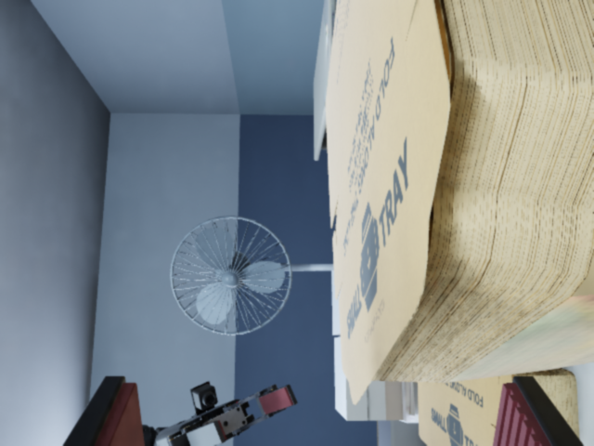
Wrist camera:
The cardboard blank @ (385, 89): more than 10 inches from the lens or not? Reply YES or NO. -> NO.
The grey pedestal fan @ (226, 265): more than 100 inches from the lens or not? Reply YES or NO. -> NO.
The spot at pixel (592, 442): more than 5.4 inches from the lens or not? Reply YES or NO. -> YES.
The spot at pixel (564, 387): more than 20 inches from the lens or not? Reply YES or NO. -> NO.
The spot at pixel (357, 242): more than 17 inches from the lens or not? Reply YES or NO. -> NO.
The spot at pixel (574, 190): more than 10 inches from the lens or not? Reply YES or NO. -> NO.
